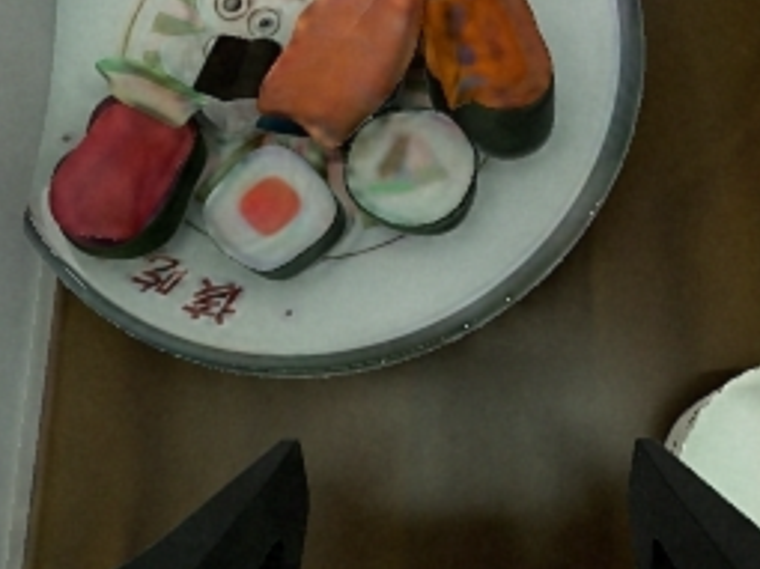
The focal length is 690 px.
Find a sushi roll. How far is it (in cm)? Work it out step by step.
Location: (430, 186)
Endpoints: (343, 171), (476, 171)
Apparent size = 476 - 343 = 133 px
Real size ≈ 3.8 cm
Distance from the camera = focal length · real size / apparent size = 690 · 3.8 / 133 = 19.7 cm
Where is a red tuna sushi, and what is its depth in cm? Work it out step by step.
Location: (135, 180)
Endpoints: (94, 255), (167, 74)
Apparent size = √((167 - 94)² + (255 - 74)²) = 195 px
Real size ≈ 5.3 cm
Distance from the camera = focal length · real size / apparent size = 690 · 5.3 / 195 = 18.8 cm
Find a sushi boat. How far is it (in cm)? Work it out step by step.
Location: (487, 78)
Endpoints: (426, 73), (544, 45)
Apparent size = √((544 - 426)² + (73 - 45)²) = 121 px
Real size ≈ 3.2 cm
Distance from the camera = focal length · real size / apparent size = 690 · 3.2 / 121 = 18.2 cm
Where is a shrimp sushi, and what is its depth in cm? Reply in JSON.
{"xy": [317, 67], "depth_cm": 18.6}
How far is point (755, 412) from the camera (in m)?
0.193
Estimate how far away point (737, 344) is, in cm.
20.2
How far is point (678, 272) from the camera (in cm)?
20.6
